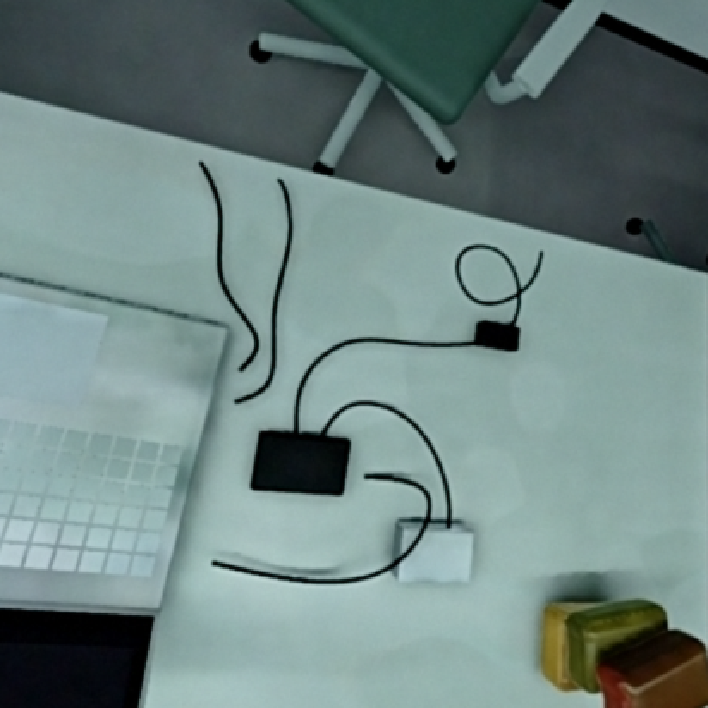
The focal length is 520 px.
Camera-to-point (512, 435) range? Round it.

23 in.

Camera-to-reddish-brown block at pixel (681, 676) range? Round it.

19 in.

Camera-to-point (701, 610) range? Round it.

25 in.

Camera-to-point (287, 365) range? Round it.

21 in.

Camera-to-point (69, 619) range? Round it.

18 in.

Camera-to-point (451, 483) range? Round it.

23 in.

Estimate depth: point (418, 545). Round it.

21 in.

